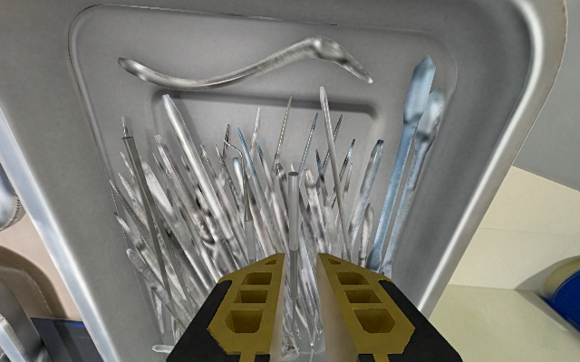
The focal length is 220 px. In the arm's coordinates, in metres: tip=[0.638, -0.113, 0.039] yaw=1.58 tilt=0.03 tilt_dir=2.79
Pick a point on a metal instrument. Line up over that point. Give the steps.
Metal instrument: at (363, 238)
Where the gripper would land: (299, 243)
Offset right in the picture ≈ 0.041 m
Offset up in the picture ≈ -0.001 m
Picture right, in the arm's axes = (cos(yaw), sin(yaw)) = (cos(1.58), sin(1.58)) = (-0.009, 1.000)
Picture up, in the arm's axes = (-sin(yaw), cos(yaw)) = (-1.000, -0.009)
Move = offset right · picture right + offset up · picture up = 0.041 · (-0.009, 1.000) + (-0.001) · (-1.000, -0.009) = (0.001, 0.041) m
Target = tip + move = (0.638, -0.113) + (0.001, 0.041) = (0.639, -0.072) m
Distance to move = √(0.001² + 0.041²) = 0.041 m
Already lined up (within 0.02 m)? 0.041 ≥ 0.02, so no
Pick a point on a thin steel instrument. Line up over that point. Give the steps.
Thin steel instrument: at (192, 230)
Where the gripper would land: (299, 243)
Offset right in the picture ≈ -0.063 m
Offset up in the picture ≈ 0.011 m
Picture right, in the arm's axes = (cos(yaw), sin(yaw)) = (cos(1.58), sin(1.58)) = (-0.009, 1.000)
Picture up, in the arm's axes = (-sin(yaw), cos(yaw)) = (-1.000, -0.009)
Move = offset right · picture right + offset up · picture up = -0.063 · (-0.009, 1.000) + 0.011 · (-1.000, -0.009) = (-0.010, -0.063) m
Target = tip + move = (0.638, -0.113) + (-0.010, -0.063) = (0.628, -0.176) m
Distance to move = √((-0.010)² + (-0.063)²) = 0.064 m
Already lined up (within 0.02 m)? 0.064 ≥ 0.02, so no
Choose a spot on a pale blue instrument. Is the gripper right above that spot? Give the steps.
Pale blue instrument: at (426, 137)
Where the gripper would land: (299, 243)
Offset right in the picture ≈ 0.062 m
Offset up in the picture ≈ 0.064 m
Picture right, in the arm's axes = (cos(yaw), sin(yaw)) = (cos(1.58), sin(1.58)) = (-0.009, 1.000)
Picture up, in the arm's axes = (-sin(yaw), cos(yaw)) = (-1.000, -0.009)
Move = offset right · picture right + offset up · picture up = 0.062 · (-0.009, 1.000) + 0.064 · (-1.000, -0.009) = (-0.065, 0.061) m
Target = tip + move = (0.638, -0.113) + (-0.065, 0.061) = (0.573, -0.052) m
Distance to move = √((-0.065)² + 0.061²) = 0.089 m
Lined up (within 0.02 m)? 0.089 ≥ 0.02, so no
